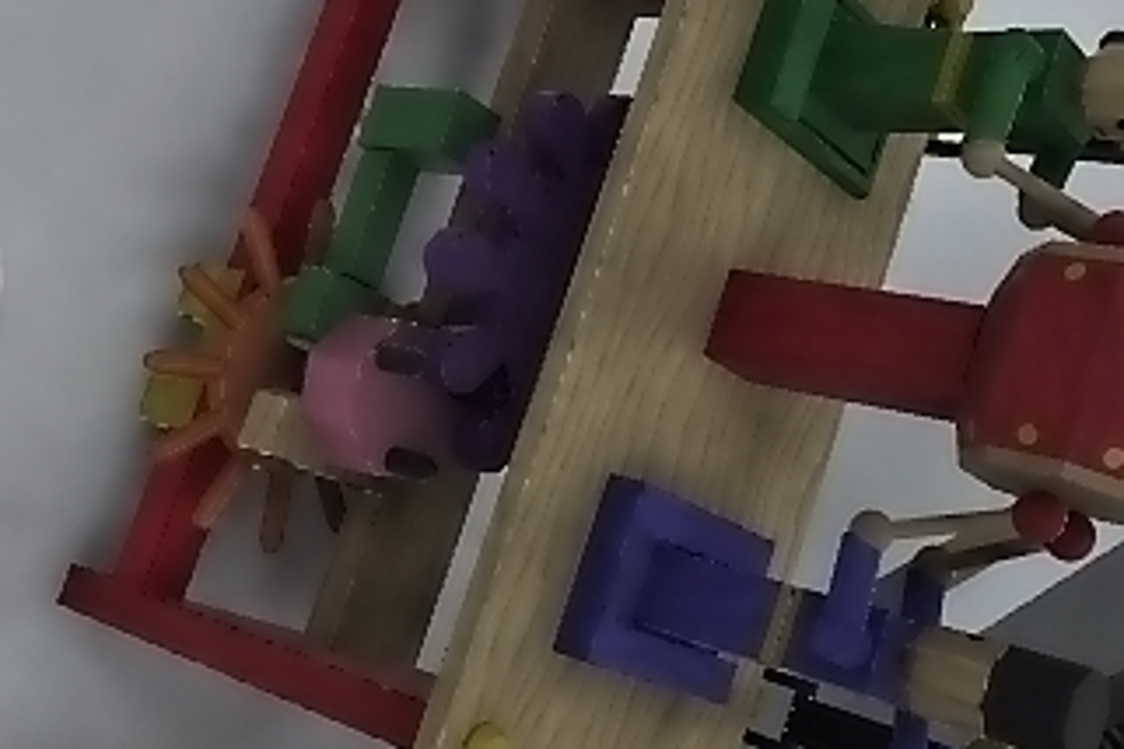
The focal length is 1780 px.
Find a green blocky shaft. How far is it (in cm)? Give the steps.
Pixel: (372, 229)
Opposite edges: (370, 286), (444, 88)
Span in pixels = sqrt((444 - 370)^2 + (286 - 88)^2) = 211 px
Physical span: about 3.8 cm
Distance from the camera = focal length * physical span / span in pixels = 1780 * 3.8 / 211 = 32.1 cm
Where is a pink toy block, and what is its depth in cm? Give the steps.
Pixel: (358, 418)
Opposite edges: (326, 338), (444, 456)
Span in pixels = sqrt((444 - 326)^2 + (456 - 338)^2) = 167 px
Physical span: about 3.0 cm
Distance from the camera = focal length * physical span / span in pixels = 1780 * 3.0 / 167 = 32.0 cm
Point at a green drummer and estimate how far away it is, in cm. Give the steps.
Pixel: (1038, 103)
Opposite edges: (1023, 223), (1048, 28)
Span in pixels = sqrt((1048 - 1023)^2 + (223 - 28)^2) = 197 px
Physical span: about 3.2 cm
Distance from the camera = focal length * physical span / span in pixels = 1780 * 3.2 / 197 = 28.9 cm
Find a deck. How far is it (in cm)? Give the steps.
Pixel: (691, 337)
Opposite edges: (567, 296), (933, 419)
Span in pixels = sqrt((933 - 567)^2 + (419 - 296)^2) = 386 px
Physical span: about 6.4 cm
Distance from the camera = focal length * physical span / span in pixels = 1780 * 6.4 / 386 = 29.5 cm
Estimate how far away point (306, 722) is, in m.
0.395
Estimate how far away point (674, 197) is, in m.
0.291
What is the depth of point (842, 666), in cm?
26.9
